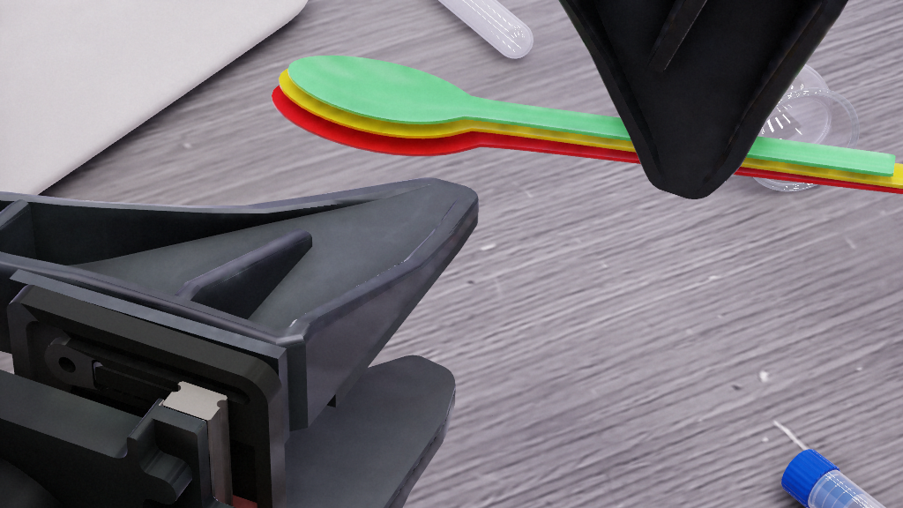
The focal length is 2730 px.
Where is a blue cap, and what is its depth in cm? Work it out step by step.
Pixel: (810, 462)
Edge pixels: (791, 495), (823, 456)
Size in the image = √((823 - 791)² + (495 - 456)²) = 50 px
Real size ≈ 1.3 cm
Distance = focal length × real size / size in the image = 2730 × 1.3 / 50 = 71.0 cm
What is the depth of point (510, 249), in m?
0.780
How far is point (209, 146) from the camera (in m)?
0.813
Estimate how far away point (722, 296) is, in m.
0.766
